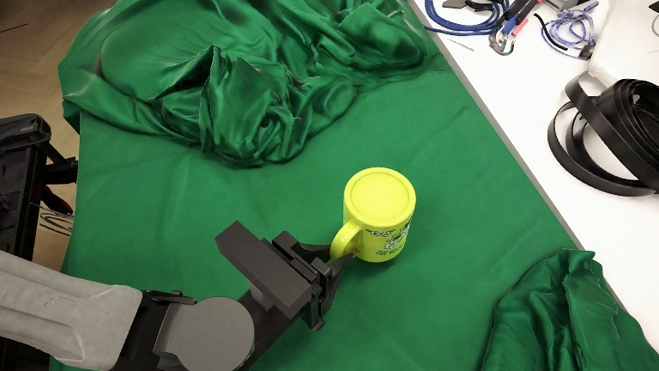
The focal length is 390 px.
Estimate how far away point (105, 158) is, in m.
0.650
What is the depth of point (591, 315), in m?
0.460
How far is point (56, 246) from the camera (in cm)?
137.6
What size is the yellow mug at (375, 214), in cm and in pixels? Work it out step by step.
Real size ≈ 12.3 cm
Endpoints: (364, 260), (387, 168)
Size in the image = √((387 − 364)² + (260 − 168)²) = 95 px
